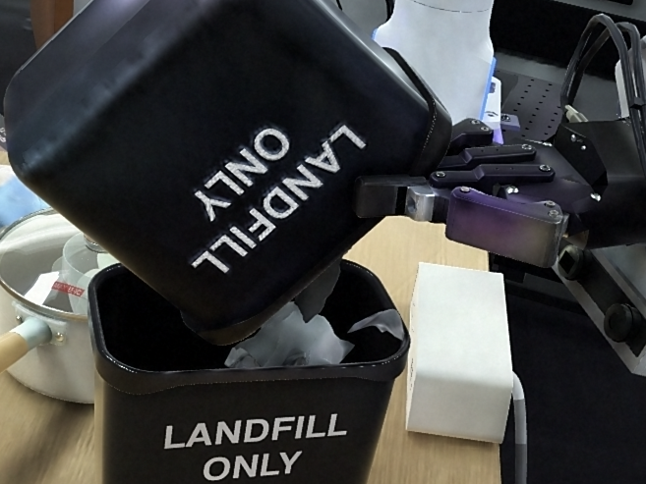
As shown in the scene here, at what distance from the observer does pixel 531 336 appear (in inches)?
95.64

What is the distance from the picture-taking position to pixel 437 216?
24.32 inches

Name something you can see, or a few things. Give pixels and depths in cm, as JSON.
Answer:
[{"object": "white box", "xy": [464, 310], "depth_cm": 96.8}, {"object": "white pot", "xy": [60, 353], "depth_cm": 86.2}, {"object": "black landfill bin", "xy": [253, 74], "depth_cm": 57.3}]

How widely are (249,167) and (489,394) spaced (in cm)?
36.7

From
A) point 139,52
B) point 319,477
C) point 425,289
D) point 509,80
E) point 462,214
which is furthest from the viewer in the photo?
point 509,80

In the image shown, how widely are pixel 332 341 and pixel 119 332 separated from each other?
0.509ft

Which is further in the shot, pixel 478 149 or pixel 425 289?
pixel 425 289

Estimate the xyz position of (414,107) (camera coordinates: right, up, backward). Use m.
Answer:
(0.048, 0.071, -0.619)

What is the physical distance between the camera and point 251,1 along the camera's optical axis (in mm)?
555

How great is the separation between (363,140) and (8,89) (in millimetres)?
194

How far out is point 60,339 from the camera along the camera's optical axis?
84.8cm

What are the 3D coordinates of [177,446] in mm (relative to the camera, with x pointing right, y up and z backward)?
(-86, -121, -699)

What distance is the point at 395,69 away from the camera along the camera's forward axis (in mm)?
639

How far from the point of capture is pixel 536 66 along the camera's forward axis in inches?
68.72

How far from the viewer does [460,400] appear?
0.893 meters

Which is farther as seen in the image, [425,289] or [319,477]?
[425,289]

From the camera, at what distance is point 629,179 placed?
0.621 meters

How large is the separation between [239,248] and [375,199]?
0.077 metres
